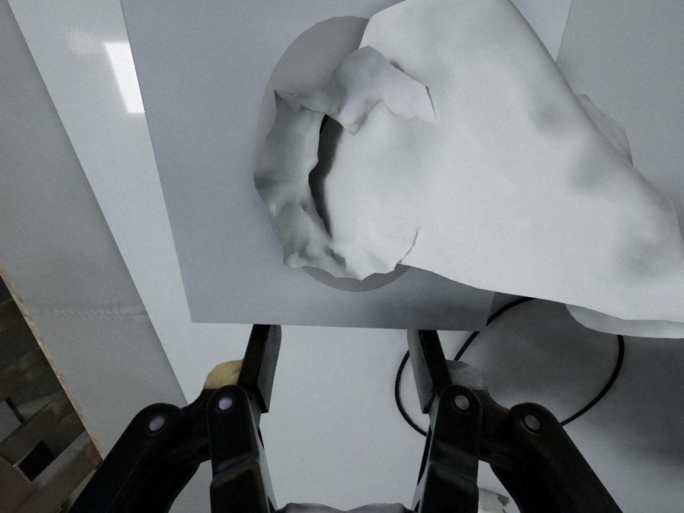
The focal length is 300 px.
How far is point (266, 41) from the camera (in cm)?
7.5
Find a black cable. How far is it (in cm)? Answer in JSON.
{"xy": [618, 367], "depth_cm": 28.4}
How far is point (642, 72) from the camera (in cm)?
18.8
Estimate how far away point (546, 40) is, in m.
0.07
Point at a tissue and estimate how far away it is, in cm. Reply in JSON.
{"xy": [428, 82], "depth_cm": 5.4}
